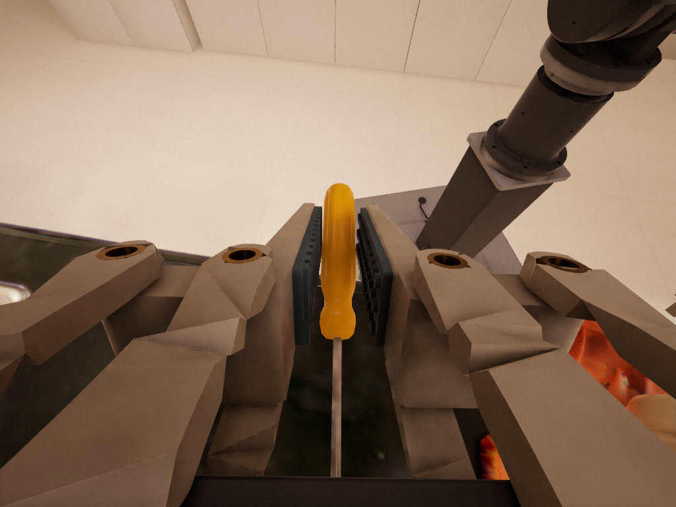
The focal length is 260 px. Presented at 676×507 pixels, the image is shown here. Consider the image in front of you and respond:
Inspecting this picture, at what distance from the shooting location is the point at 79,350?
0.447 feet

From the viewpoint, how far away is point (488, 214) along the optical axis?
53.7 cm

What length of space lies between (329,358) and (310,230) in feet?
0.292

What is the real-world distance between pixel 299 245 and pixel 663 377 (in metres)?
0.055

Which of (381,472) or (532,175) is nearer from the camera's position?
(381,472)

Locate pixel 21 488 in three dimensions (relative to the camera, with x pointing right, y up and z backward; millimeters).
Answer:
(-16, -12, -13)

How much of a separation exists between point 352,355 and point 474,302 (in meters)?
0.116

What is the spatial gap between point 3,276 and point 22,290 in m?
0.019

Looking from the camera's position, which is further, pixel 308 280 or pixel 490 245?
pixel 490 245

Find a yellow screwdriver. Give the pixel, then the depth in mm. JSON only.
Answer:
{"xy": [338, 276], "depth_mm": 95}

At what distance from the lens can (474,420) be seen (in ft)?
0.412

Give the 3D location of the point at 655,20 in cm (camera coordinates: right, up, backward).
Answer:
(32.8, 24.1, -27.2)

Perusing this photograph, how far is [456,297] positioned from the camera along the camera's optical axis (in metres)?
0.033

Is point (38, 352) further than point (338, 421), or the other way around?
point (338, 421)

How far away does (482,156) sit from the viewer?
1.564ft

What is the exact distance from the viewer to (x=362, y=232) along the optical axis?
0.083 meters

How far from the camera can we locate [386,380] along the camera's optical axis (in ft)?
0.435

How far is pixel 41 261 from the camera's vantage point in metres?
0.159
